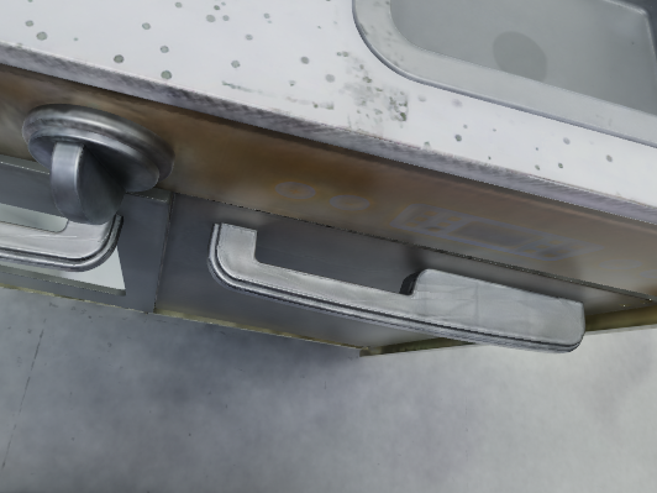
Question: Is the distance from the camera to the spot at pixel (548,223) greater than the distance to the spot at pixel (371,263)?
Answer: no

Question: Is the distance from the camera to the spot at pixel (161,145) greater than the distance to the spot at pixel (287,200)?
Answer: no

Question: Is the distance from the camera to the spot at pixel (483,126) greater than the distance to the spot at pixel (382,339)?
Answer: no

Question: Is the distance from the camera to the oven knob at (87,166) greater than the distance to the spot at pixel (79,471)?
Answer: no

